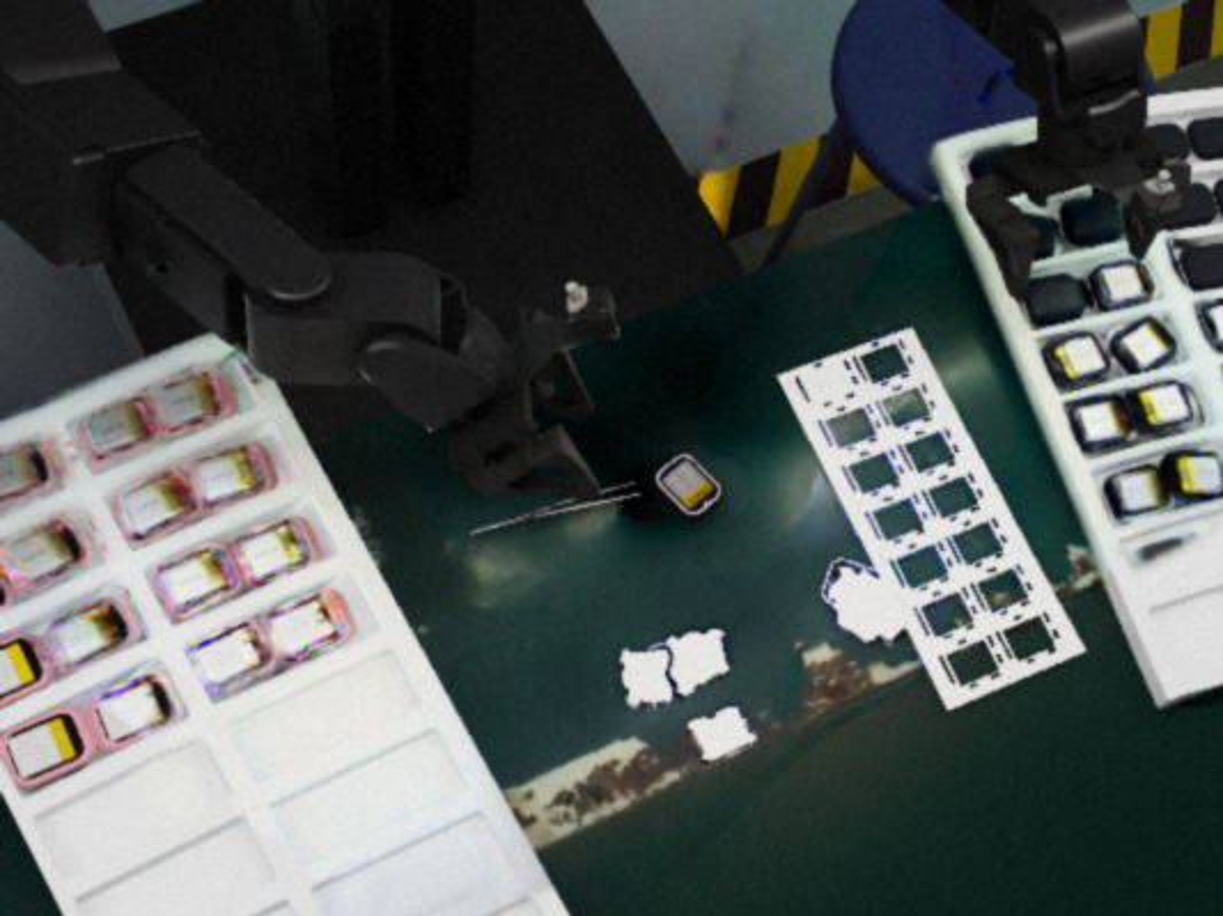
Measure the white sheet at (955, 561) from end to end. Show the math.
Real size ≈ 27.8 cm
Opposite edges: (848, 351), (1016, 679)
Apparent size = √((1016 − 848)² + (679 − 351)²) = 369 px
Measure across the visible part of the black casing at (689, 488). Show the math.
Real size ≈ 5.0 cm
Opposite edges: (664, 463), (712, 511)
Apparent size = √((712 − 664)² + (511 − 463)²) = 68 px
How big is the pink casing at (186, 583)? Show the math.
Real size ≈ 5.4 cm
Opposite edges: (158, 596), (238, 560)
Apparent size = √((238 − 158)² + (596 − 560)²) = 88 px
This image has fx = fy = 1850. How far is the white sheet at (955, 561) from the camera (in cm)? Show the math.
Distance from the camera = focal length × real size ÷ apparent size = 1850 × 27.8 ÷ 369 = 139.4 cm
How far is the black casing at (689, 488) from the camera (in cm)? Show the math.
Distance from the camera = focal length × real size ÷ apparent size = 1850 × 5.0 ÷ 68 = 136.0 cm
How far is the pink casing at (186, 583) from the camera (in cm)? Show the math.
Distance from the camera = focal length × real size ÷ apparent size = 1850 × 5.4 ÷ 88 = 113.5 cm
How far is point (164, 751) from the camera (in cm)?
113.9
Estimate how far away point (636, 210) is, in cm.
200.6
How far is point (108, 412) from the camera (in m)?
1.23
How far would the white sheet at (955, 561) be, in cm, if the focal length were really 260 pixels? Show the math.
Distance from the camera = focal length × real size ÷ apparent size = 260 × 27.8 ÷ 369 = 19.6 cm
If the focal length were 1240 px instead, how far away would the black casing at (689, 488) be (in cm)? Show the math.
Distance from the camera = focal length × real size ÷ apparent size = 1240 × 5.0 ÷ 68 = 91.2 cm
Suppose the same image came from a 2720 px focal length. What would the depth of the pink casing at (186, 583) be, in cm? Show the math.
Distance from the camera = focal length × real size ÷ apparent size = 2720 × 5.4 ÷ 88 = 166.9 cm
